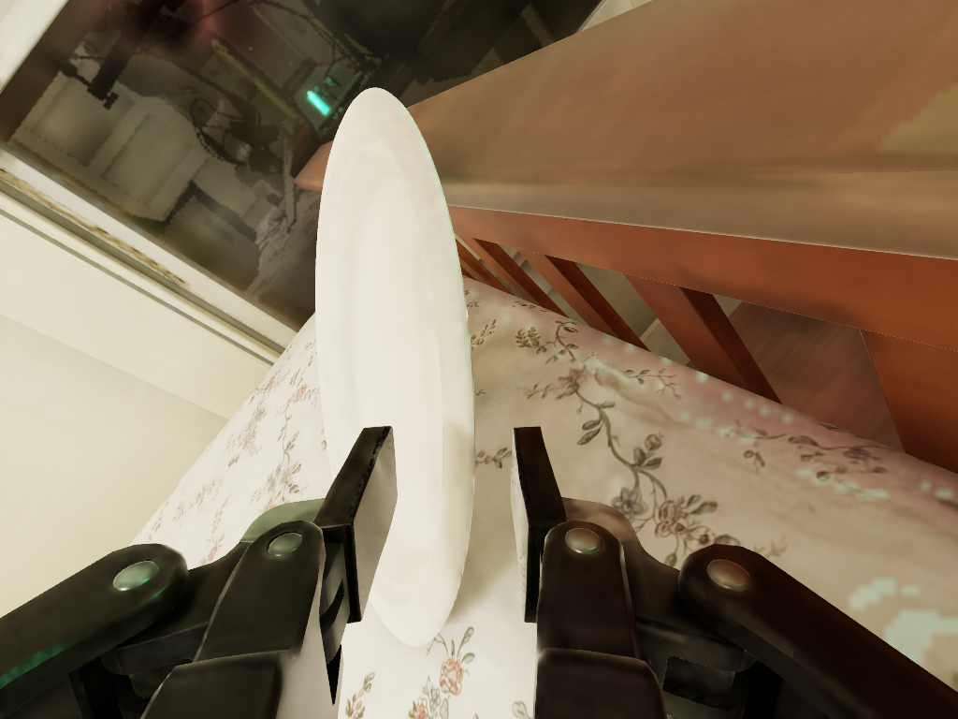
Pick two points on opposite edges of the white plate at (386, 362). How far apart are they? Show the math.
Physical span ≈ 21.3 cm
Opposite edges: (374, 88), (416, 645)
Span in the image = sqrt((416 - 374)^2 + (645 - 88)^2) = 559 px
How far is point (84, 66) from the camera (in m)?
0.573
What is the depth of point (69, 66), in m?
0.568
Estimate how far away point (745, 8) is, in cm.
9.2
